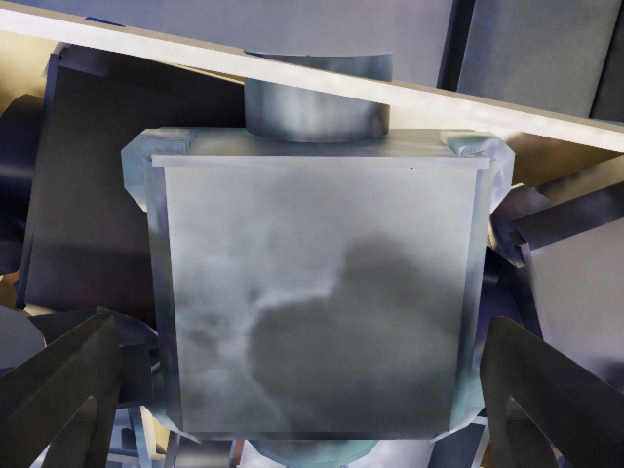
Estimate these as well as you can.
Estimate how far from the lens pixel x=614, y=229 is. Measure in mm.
~131 millimetres

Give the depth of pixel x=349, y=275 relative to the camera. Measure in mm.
~106 millimetres

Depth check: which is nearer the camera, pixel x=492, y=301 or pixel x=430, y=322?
pixel x=430, y=322

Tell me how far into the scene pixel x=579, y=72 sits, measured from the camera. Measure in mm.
~673 millimetres

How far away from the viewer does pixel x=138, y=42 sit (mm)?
~93 millimetres

